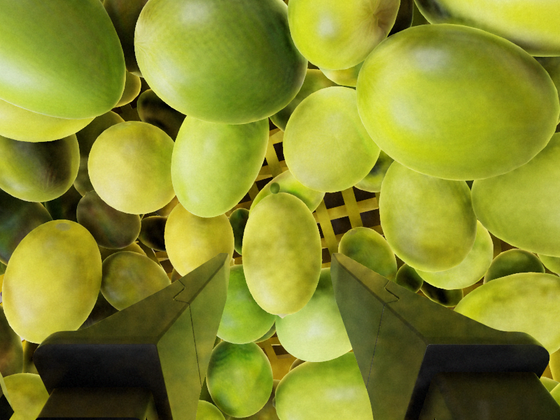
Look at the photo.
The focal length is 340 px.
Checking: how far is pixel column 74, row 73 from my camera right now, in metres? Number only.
0.085

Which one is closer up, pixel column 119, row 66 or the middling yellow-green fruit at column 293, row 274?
pixel column 119, row 66

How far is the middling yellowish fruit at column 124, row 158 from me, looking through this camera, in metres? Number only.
0.139

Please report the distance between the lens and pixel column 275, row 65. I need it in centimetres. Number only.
9.0

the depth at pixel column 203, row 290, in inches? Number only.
4.2

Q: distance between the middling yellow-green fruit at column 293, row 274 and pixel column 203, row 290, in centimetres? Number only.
4.5

